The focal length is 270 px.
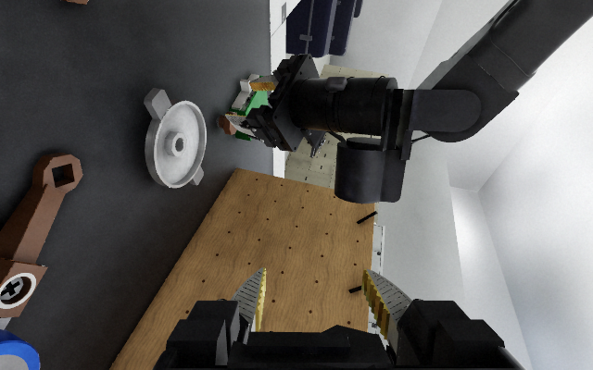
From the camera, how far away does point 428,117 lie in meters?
0.23

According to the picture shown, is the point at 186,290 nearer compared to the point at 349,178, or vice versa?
the point at 349,178

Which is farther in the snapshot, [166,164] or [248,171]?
[248,171]

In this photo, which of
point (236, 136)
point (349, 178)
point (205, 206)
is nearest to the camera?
point (349, 178)

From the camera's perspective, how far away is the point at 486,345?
3.11 inches

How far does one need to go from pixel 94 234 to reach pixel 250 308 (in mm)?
243

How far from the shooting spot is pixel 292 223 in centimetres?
52.9

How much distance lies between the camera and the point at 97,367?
0.33m

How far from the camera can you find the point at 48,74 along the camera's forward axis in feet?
0.68

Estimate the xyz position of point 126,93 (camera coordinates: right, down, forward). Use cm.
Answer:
(-18.0, -9.7, 28.2)

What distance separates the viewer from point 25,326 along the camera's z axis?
23.2 cm

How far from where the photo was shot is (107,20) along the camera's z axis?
0.24 m

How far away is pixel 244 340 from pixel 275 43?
82.8 cm

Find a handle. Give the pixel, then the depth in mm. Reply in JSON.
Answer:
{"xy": [43, 196], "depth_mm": 208}

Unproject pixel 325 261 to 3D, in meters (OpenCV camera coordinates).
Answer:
(0.052, 0.136, 0.475)

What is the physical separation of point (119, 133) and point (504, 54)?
1.202 ft

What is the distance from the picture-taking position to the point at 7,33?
17.8 centimetres

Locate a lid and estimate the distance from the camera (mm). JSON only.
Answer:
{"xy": [165, 152], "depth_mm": 348}
